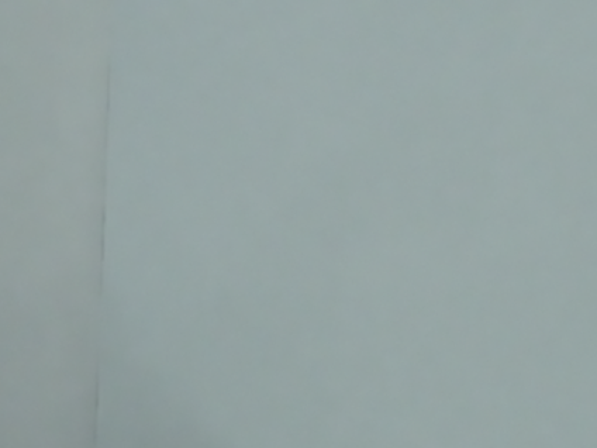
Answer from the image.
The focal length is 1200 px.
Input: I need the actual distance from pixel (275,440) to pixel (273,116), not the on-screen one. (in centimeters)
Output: 4.4 cm.
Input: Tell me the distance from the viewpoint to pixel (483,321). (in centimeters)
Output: 15.4 cm.
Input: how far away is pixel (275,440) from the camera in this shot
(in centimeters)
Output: 14.9 cm.
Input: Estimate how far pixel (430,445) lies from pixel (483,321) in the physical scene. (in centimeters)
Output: 1.7 cm.
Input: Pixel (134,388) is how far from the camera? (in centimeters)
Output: 15.1 cm.
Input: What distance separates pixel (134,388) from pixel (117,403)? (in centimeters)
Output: 0.3 cm.
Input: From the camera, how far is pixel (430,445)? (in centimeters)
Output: 14.9 cm.
